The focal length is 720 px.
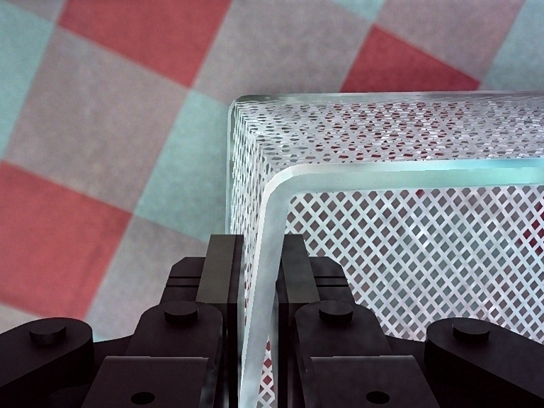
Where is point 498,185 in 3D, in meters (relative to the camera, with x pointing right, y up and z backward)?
(0.036, 0.003, -0.115)

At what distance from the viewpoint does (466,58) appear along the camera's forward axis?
0.223 metres

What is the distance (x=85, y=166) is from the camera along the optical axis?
0.206 meters

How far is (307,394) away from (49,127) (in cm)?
13.8

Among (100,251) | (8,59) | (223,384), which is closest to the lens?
(223,384)

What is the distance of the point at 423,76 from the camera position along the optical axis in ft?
0.727

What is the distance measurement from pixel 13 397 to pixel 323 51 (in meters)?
0.149

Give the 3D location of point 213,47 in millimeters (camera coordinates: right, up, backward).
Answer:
(-17, 44, -205)

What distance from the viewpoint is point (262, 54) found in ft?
0.685

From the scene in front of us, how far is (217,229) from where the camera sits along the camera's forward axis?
22.1 centimetres

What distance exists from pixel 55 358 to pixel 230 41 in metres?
0.132

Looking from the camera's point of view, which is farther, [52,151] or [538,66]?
[538,66]

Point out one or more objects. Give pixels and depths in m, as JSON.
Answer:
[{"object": "white wire mesh basket", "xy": [263, 264], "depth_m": 0.118}]

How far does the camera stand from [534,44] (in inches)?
8.93

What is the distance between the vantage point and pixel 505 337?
0.330 feet

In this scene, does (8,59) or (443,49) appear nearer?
(8,59)

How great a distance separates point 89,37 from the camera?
0.197 meters

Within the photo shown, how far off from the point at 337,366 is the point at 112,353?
38mm
